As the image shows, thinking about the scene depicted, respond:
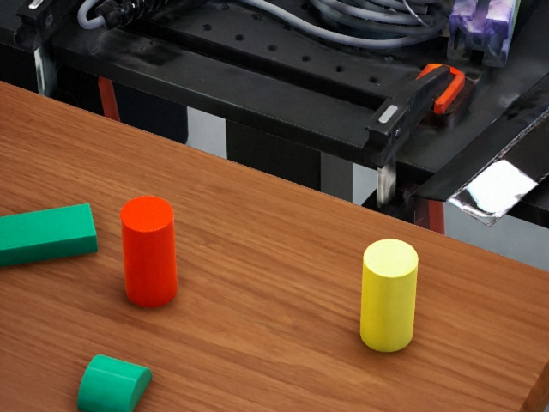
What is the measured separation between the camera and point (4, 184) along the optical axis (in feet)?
4.154

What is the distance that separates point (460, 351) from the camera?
3.812 feet

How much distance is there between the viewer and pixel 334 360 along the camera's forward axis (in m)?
1.158

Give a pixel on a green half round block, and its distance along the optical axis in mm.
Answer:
[121,379], 1123 mm

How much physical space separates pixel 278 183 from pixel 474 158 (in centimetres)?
14.0

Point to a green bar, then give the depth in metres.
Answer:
(22, 238), 1.210 metres

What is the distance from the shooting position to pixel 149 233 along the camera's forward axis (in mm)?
1147

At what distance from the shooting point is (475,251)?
4.003ft

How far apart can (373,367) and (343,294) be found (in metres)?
0.059

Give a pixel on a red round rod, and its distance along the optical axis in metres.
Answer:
(152, 234), 1.148 metres

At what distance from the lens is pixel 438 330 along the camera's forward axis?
1.174 metres

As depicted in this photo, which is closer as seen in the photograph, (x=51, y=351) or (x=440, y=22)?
(x=51, y=351)

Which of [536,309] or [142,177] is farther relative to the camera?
[142,177]

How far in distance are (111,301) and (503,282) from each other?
8.97 inches

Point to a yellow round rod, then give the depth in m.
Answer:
(384, 290), 1.128 m

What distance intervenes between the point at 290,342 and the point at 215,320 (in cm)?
4.6

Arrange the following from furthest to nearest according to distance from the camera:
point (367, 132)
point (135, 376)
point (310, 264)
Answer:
point (367, 132)
point (310, 264)
point (135, 376)

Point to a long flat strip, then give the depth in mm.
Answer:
(506,164), 1312 mm

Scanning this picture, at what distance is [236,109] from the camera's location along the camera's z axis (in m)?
1.386

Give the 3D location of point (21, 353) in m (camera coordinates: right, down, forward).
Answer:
(-0.142, 0.083, 1.163)

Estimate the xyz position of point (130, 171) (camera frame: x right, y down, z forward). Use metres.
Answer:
(-0.088, -0.021, 1.274)

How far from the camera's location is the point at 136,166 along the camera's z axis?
4.189 ft
